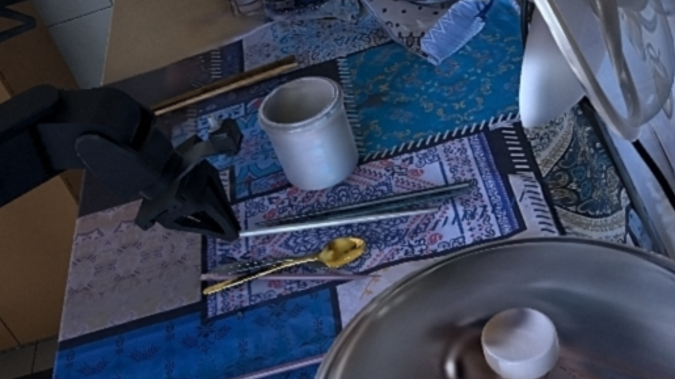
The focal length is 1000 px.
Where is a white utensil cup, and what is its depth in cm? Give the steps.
Position in the image: (296, 139)
Edges: (288, 82), (339, 183)
Apparent span = √((339 - 288)² + (183 - 82)²) = 113 px
Physical span ≈ 12.7 cm
Distance = focal length · physical span / apparent span = 1000 · 12.7 / 113 = 112.4 cm
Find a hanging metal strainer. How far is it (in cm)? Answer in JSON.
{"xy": [610, 67], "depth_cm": 35.7}
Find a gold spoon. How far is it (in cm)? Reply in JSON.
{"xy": [330, 255], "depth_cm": 102.5}
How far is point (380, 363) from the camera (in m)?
0.541
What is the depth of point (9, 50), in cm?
189.9
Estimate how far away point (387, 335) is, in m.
0.556
